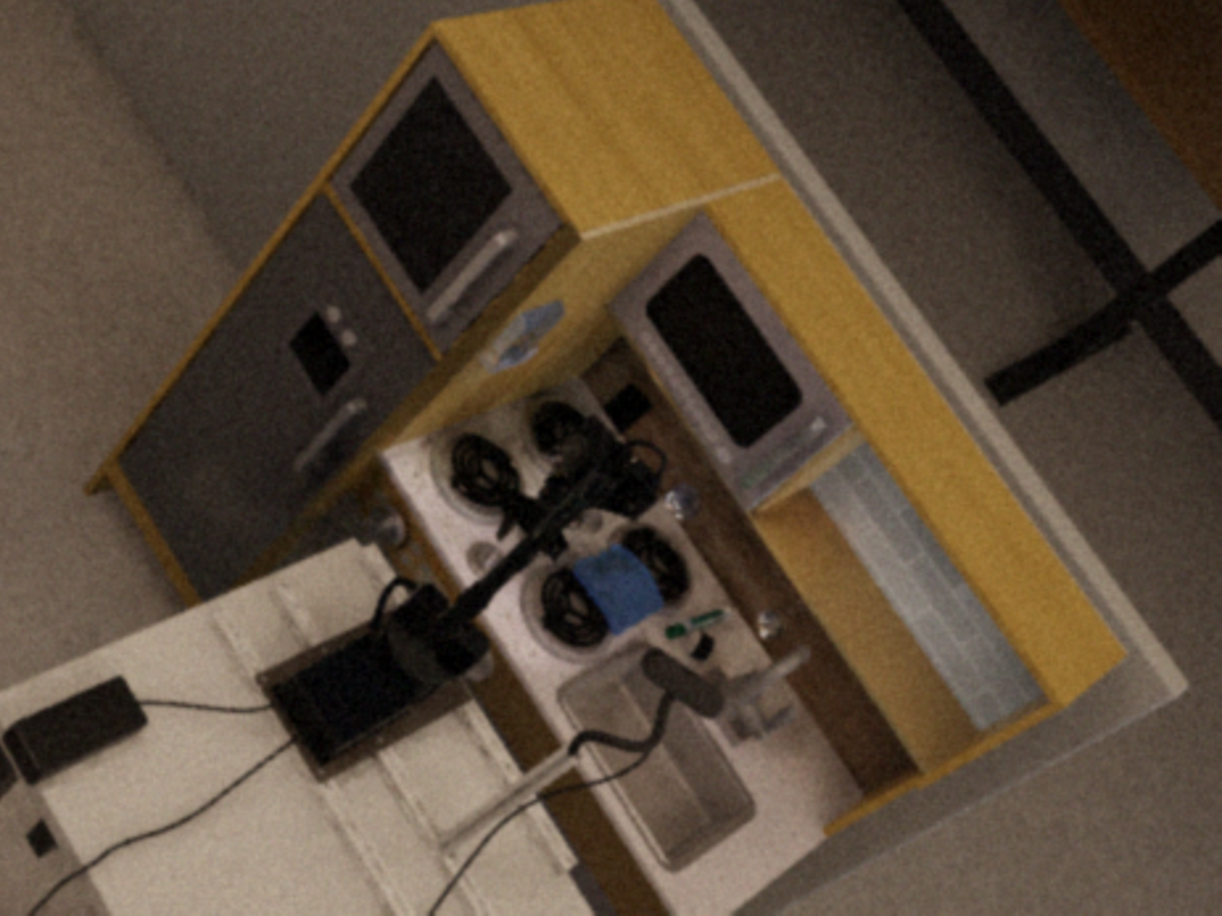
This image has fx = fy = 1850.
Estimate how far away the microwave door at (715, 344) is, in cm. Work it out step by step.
Real span ≈ 30.2 cm
Endpoints: (654, 258), (801, 466)
Span in pixels = √((801 − 654)² + (466 − 258)²) = 255 px
Depth = focal length × real span / span in pixels = 1850 × 30.2 / 255 = 219.1 cm
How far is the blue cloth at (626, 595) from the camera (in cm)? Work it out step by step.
Real span ≈ 10.2 cm
Endpoints: (599, 552), (642, 620)
Span in pixels = √((642 − 599)² + (620 − 552)²) = 80 px
Depth = focal length × real span / span in pixels = 1850 × 10.2 / 80 = 235.9 cm
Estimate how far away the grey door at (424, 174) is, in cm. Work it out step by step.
Real span ≈ 25.2 cm
Endpoints: (382, 113), (503, 289)
Span in pixels = √((503 − 382)² + (289 − 113)²) = 214 px
Depth = focal length × real span / span in pixels = 1850 × 25.2 / 214 = 217.9 cm
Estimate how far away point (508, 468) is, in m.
2.35
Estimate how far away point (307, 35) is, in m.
2.84
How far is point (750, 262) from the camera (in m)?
2.11
